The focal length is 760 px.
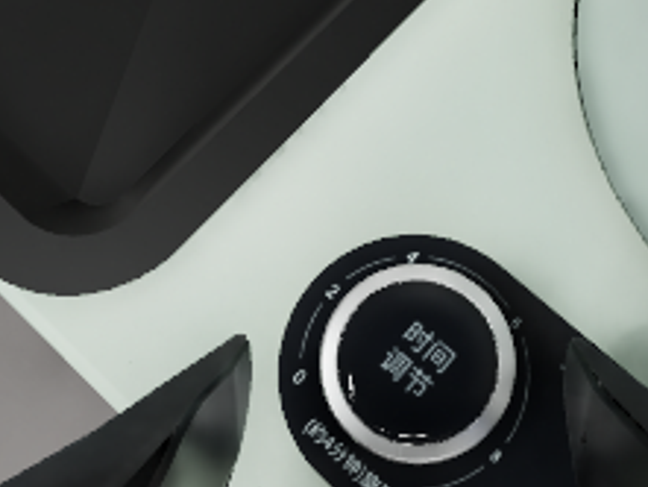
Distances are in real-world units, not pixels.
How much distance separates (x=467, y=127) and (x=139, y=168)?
0.231 ft

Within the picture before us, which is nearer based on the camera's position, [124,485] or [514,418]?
[124,485]

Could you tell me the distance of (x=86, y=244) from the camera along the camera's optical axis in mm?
154

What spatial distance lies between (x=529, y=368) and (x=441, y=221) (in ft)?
0.108

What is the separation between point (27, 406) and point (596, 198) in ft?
0.495

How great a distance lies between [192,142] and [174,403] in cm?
7.3

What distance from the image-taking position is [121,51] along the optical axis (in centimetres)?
17.4

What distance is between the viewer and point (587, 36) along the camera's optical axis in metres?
0.148

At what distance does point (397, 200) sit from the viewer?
152 millimetres

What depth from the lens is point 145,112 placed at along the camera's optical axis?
17.0 cm

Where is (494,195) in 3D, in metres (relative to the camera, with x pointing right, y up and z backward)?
(0.034, 0.010, -0.150)

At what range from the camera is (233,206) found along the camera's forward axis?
0.507ft

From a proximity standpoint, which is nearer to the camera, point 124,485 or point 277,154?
point 124,485

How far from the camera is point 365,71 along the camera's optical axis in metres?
0.159

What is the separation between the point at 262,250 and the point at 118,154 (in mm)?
41

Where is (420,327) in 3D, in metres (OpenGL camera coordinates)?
(0.016, -0.014, -0.125)

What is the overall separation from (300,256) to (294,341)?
1.7cm

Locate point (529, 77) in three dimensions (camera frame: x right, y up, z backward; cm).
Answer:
(4.4, 3.5, -15.6)

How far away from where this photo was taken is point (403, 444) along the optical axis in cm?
12.2

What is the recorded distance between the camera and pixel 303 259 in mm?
151
